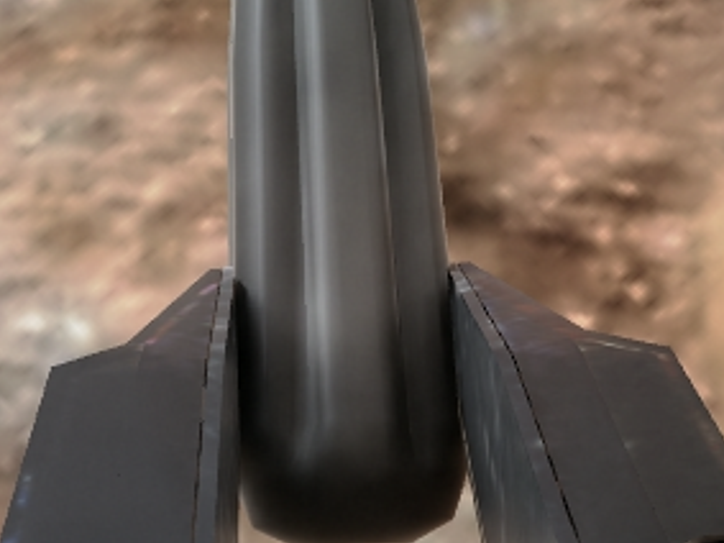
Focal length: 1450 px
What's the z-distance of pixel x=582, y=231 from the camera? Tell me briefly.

Looks like 200 millimetres.

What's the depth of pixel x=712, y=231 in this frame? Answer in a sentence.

It's 199 millimetres away.

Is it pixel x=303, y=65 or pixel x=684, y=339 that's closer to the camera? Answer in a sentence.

The nearer one is pixel x=303, y=65.

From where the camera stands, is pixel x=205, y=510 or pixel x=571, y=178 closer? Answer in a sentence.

It's pixel x=205, y=510.

